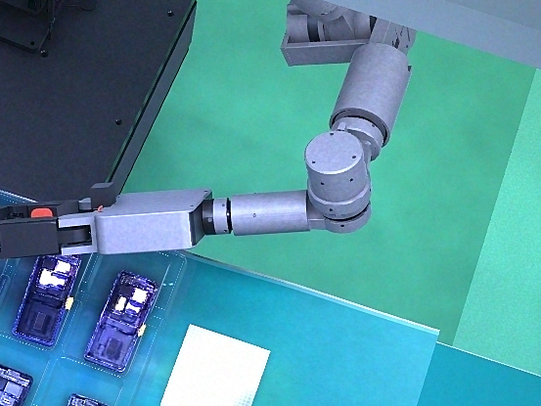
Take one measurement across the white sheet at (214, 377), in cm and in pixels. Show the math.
Actual span ≈ 10.3 cm
Opposite edges: (175, 364), (255, 392)
Apparent span = √((255 − 175)² + (392 − 364)²) = 85 px
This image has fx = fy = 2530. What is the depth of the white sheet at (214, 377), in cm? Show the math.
Depth = focal length × actual span ÷ apparent span = 2530 × 10.3 ÷ 85 = 306.6 cm
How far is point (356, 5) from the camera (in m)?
1.932
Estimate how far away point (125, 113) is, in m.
3.667
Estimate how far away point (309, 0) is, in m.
2.917
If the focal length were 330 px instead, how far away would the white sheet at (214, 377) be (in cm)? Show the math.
Depth = focal length × actual span ÷ apparent span = 330 × 10.3 ÷ 85 = 40.0 cm
